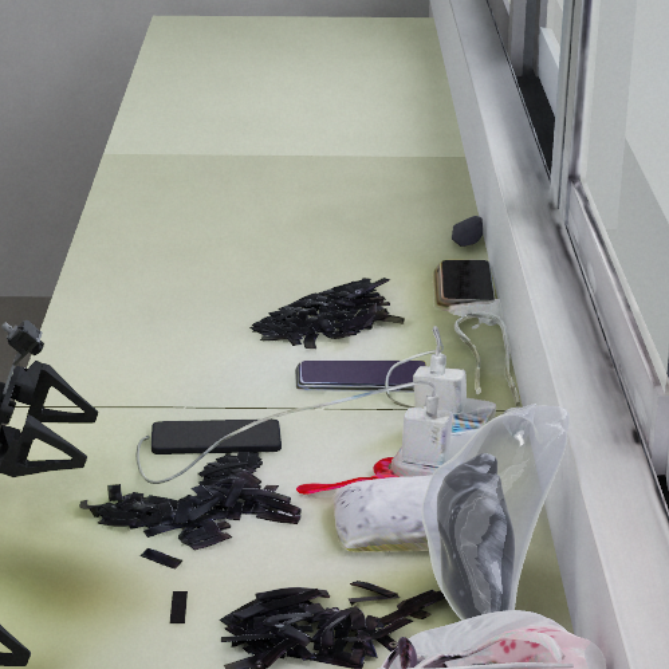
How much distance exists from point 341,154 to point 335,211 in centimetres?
28.4

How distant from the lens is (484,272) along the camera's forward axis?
2573 millimetres

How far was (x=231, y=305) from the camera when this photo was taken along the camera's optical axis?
2487 millimetres

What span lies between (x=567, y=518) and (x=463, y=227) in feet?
3.285

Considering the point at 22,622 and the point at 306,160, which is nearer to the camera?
the point at 22,622

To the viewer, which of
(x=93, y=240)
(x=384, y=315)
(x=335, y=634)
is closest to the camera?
(x=335, y=634)

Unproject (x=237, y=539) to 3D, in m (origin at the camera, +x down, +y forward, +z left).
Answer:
(0.215, 1.903, 0.101)

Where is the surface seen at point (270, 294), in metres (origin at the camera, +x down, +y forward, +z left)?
(-0.056, 2.524, 0.089)

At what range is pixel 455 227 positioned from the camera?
2760 mm

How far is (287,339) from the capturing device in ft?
7.812

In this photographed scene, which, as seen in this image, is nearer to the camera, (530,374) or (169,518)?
(169,518)

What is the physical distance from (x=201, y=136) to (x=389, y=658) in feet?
5.730

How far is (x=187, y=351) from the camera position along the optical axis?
2342 millimetres

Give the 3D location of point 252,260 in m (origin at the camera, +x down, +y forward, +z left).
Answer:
(-0.107, 2.641, 0.119)

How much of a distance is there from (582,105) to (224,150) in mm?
955

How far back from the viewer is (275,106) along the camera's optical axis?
3.359 m

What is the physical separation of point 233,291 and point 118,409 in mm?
397

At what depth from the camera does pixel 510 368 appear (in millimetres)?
2308

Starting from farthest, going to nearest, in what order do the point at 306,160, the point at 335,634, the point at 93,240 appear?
the point at 306,160, the point at 93,240, the point at 335,634

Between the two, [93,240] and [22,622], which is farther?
[93,240]

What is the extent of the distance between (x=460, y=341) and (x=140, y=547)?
2.149 feet

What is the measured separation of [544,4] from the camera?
10.059 feet

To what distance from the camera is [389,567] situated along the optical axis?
1.855 metres
